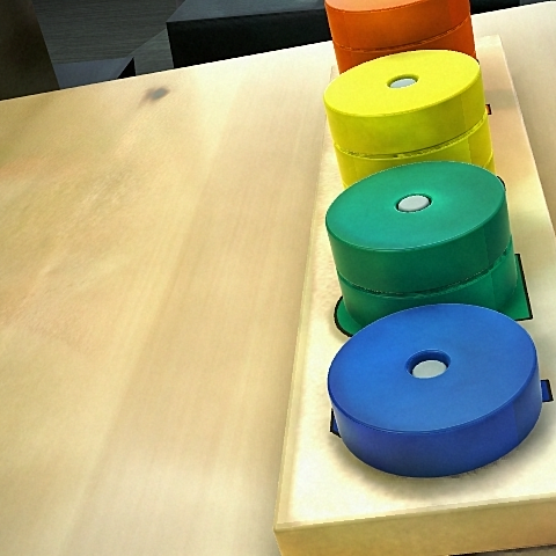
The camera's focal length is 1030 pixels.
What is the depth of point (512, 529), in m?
0.167
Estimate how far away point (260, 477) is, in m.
0.200
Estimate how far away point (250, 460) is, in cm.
20.4
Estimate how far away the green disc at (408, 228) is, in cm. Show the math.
Actual size ≈ 3.6 cm
Endpoints: (330, 244), (507, 209)
Size in the image = √((507 - 330)² + (244 - 209)²) = 180 px
Distance = focal length × actual size / size in the image = 1030 × 3.6 / 180 = 20.6 cm
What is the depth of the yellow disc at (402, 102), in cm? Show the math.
Actual size ≈ 3.6 cm
Endpoints: (328, 118), (482, 87)
Size in the image = √((482 - 328)² + (118 - 87)²) = 157 px
Distance = focal length × actual size / size in the image = 1030 × 3.6 / 157 = 23.6 cm
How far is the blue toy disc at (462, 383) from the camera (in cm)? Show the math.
Actual size ≈ 3.6 cm
Endpoints: (335, 416), (538, 365)
Size in the image = √((538 - 335)² + (416 - 365)²) = 209 px
Distance = focal length × actual size / size in the image = 1030 × 3.6 / 209 = 17.7 cm
